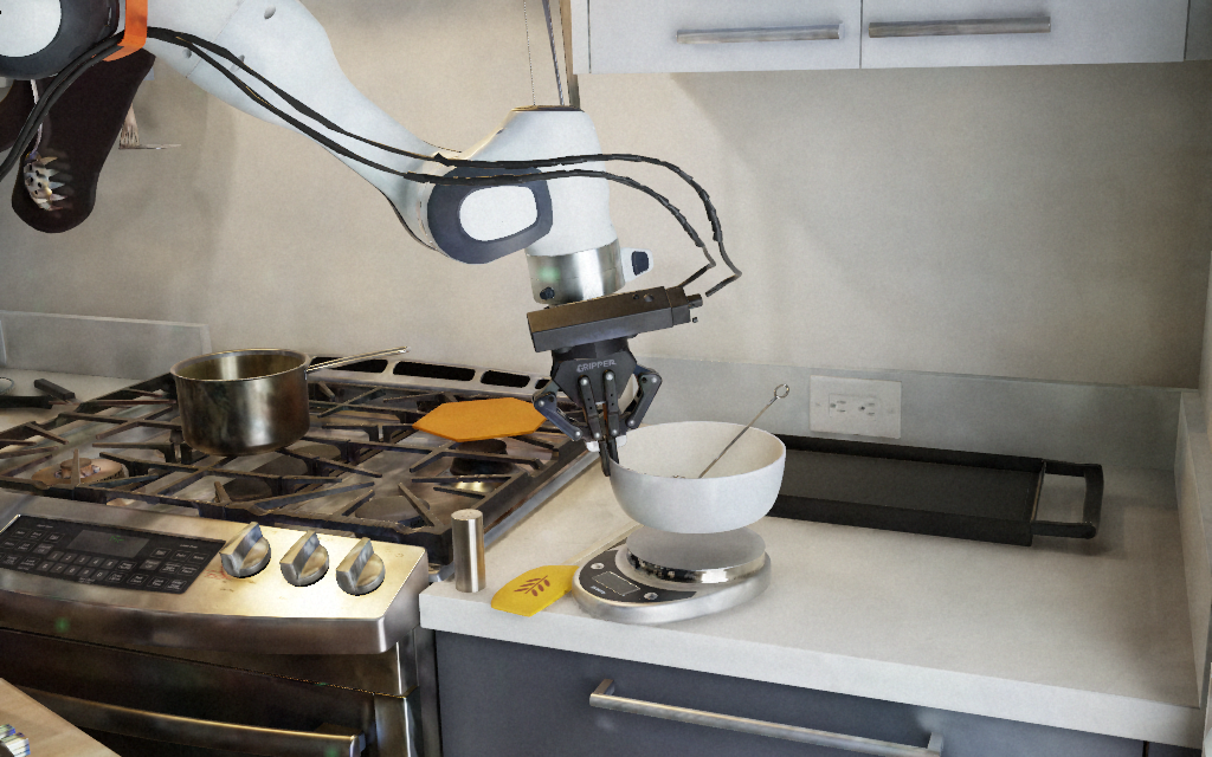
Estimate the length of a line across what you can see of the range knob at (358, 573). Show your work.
Actual span: about 5.1 cm
Edge pixels: (342, 590), (377, 555)
Span in pixels = sqrt((377 - 342)^2 + (590 - 555)^2) = 49 px
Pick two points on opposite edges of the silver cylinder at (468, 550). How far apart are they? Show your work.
Actual span: about 8.5 cm
Edge pixels: (466, 508), (471, 592)
Span in pixels = sqrt((471 - 466)^2 + (592 - 508)^2) = 84 px
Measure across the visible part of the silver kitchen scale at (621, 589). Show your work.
Actual span: about 19.6 cm
Edge pixels: (574, 576), (771, 576)
Span in pixels = 771 - 574 = 197 px
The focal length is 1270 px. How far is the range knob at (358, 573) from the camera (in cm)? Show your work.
Depth = focal length * actual span / span in pixels = 1270 * 5.1 / 49 = 132.2 cm
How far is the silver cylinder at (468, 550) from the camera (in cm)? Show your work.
Depth = focal length * actual span / span in pixels = 1270 * 8.5 / 84 = 128.5 cm
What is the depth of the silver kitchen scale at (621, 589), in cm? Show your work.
Depth = focal length * actual span / span in pixels = 1270 * 19.6 / 197 = 126.4 cm
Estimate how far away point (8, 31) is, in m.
0.916
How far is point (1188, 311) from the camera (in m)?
1.565
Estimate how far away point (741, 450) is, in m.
1.333
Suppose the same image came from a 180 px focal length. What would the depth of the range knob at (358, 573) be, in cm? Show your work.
Depth = focal length * actual span / span in pixels = 180 * 5.1 / 49 = 18.7 cm
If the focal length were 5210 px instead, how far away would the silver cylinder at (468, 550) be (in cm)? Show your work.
Depth = focal length * actual span / span in pixels = 5210 * 8.5 / 84 = 527.2 cm
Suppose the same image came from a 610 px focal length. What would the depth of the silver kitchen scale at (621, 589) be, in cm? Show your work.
Depth = focal length * actual span / span in pixels = 610 * 19.6 / 197 = 60.7 cm
